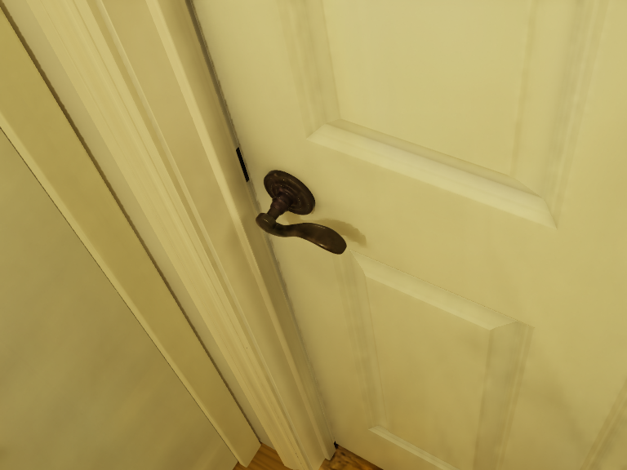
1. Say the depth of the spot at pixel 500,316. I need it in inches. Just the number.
30.3
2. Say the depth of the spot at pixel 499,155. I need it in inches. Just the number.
22.0
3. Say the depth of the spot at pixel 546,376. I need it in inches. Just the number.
31.2
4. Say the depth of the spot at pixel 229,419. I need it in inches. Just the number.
53.9
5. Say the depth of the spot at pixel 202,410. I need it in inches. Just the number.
50.9
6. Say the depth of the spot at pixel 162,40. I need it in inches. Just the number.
24.4
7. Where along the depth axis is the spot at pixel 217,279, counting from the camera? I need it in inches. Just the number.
34.3
